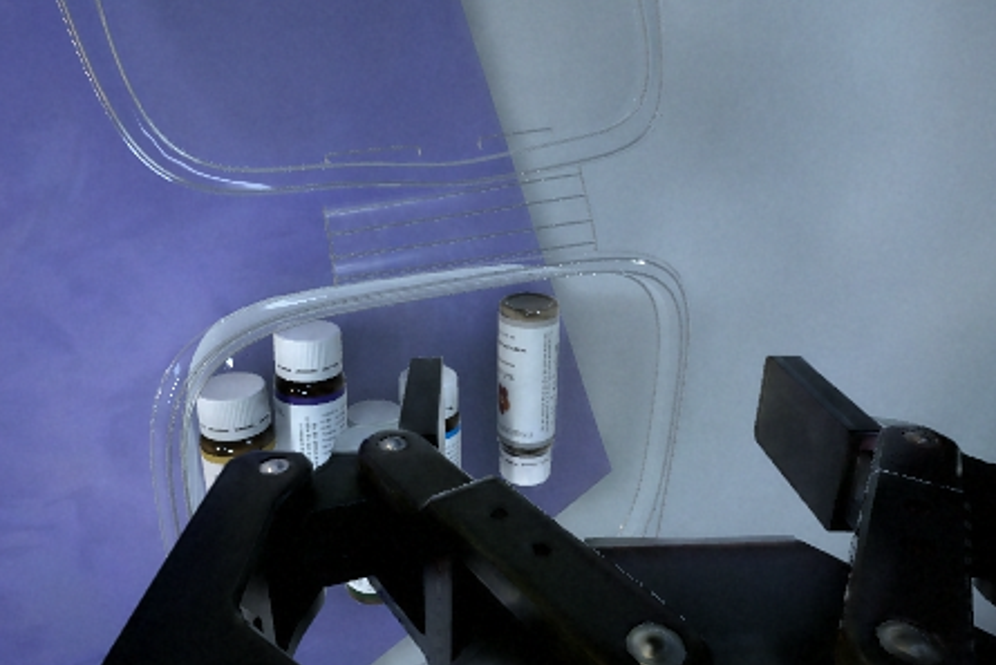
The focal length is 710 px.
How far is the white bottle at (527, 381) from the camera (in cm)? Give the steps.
Physical span ≈ 6.5 cm
Edge pixels: (525, 454), (530, 293)
Span in pixels = √((530 − 525)² + (454 − 293)²) = 161 px
Distance from the camera = focal length × physical span / span in pixels = 710 × 6.5 / 161 = 28.7 cm
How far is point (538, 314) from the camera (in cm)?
26.7
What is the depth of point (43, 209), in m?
0.195
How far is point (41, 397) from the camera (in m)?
0.211
